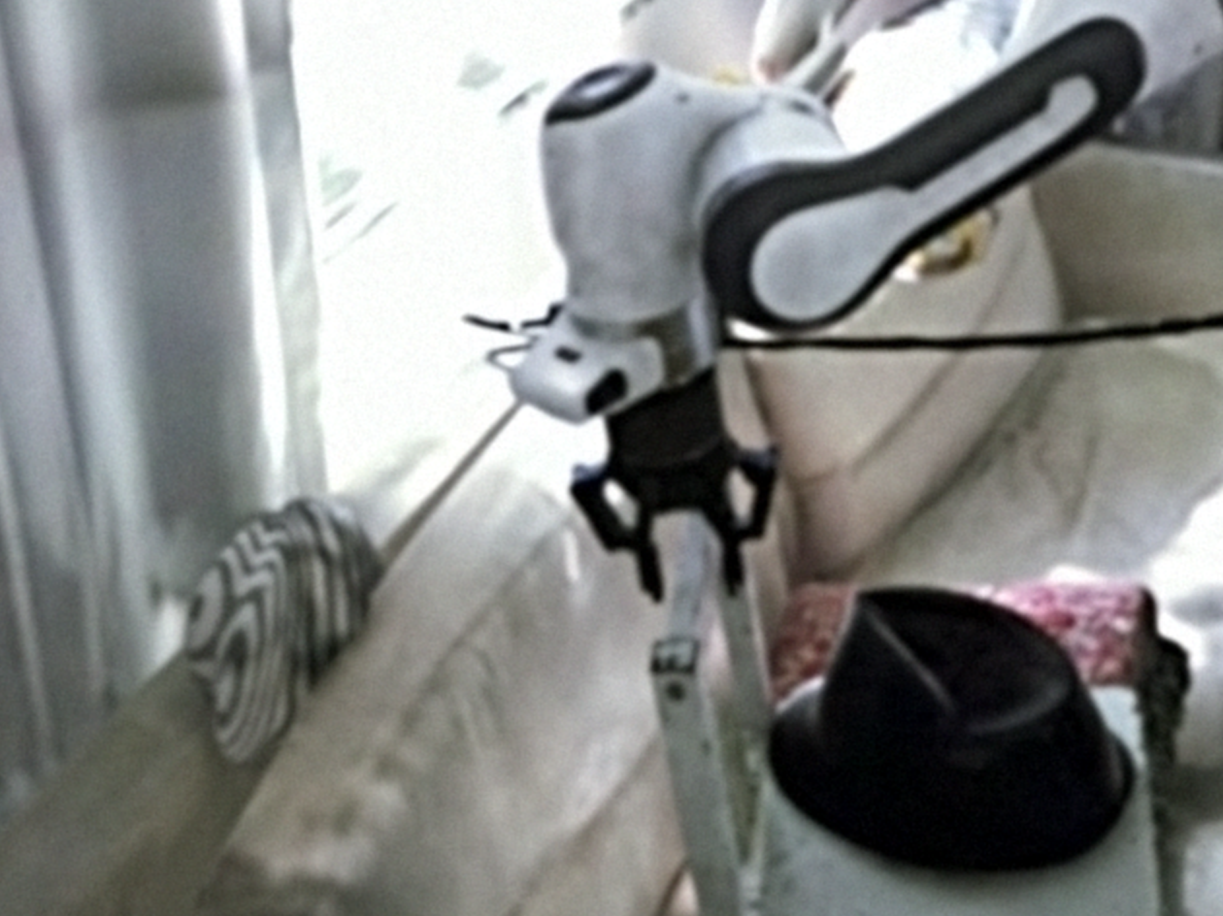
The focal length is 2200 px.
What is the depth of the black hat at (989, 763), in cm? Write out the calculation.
Physical size ≈ 22.9 cm
Opposite edges: (828, 661), (1110, 839)
Size in the image = sqrt((1110 - 828)^2 + (839 - 661)^2) = 333 px
Depth = focal length * physical size / size in the image = 2200 * 22.9 / 333 = 151.3 cm
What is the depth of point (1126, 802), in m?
1.477
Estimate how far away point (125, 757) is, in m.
1.600
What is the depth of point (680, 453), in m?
1.331
